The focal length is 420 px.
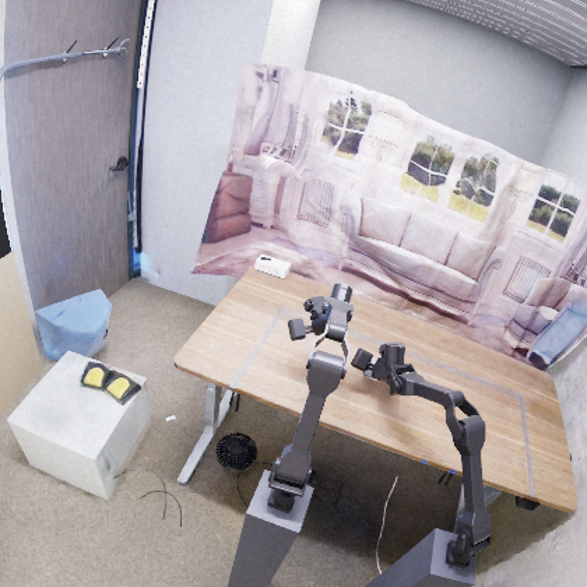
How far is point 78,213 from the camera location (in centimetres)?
221.5

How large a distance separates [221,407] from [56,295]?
1219mm

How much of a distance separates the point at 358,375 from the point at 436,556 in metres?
0.663

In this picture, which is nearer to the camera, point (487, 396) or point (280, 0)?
point (487, 396)

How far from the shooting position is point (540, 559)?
1100mm

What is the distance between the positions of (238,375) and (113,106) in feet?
6.115

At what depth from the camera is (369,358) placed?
4.063 ft

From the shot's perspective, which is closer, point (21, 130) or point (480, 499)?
point (480, 499)

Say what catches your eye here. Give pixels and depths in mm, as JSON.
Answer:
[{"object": "blue bin", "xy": [88, 320], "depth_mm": 1936}, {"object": "white box", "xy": [102, 431], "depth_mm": 1527}, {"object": "floor fan", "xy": [238, 450], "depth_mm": 1912}]

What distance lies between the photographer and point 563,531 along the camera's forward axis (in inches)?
41.93

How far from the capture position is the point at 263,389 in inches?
49.09

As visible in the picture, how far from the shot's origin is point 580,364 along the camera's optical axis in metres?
1.485

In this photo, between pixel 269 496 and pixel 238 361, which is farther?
pixel 238 361

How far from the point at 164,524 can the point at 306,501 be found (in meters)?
1.013

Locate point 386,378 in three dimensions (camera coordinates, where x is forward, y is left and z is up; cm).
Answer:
(114.8, -26.7, -23.7)

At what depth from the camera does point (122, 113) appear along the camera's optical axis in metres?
2.253

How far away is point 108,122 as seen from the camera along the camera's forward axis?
7.101ft

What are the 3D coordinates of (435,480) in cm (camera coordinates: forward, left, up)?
(207.4, -81.3, -102.7)
